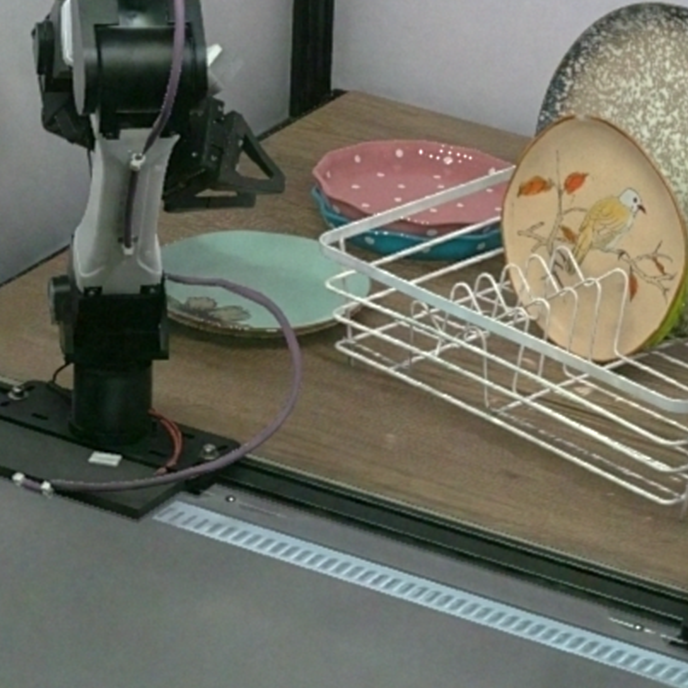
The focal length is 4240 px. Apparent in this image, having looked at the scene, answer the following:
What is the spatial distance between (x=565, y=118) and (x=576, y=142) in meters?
0.03

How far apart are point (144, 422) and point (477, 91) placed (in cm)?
80.9

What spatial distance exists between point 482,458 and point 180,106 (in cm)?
42.9

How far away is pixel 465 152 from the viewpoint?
3.80 metres

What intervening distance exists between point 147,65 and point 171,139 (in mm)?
77

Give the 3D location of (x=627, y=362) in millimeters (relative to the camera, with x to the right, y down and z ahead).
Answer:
(233, 15, 3489)

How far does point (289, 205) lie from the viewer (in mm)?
3756

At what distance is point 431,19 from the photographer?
13.066 feet

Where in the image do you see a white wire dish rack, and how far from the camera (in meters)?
(352, 263), 3.370 meters

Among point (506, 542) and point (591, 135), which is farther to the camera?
point (591, 135)

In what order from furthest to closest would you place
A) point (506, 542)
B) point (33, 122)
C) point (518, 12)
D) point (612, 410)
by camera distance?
point (518, 12), point (33, 122), point (612, 410), point (506, 542)

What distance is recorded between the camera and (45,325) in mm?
3509

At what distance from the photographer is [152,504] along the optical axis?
10.525ft

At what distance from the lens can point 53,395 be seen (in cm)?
335.2

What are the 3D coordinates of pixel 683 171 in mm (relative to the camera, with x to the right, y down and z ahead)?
(278, -141, 3470)

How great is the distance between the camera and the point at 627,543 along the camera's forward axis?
319.6cm

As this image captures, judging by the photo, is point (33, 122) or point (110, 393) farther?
point (33, 122)

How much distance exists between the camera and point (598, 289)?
11.165ft
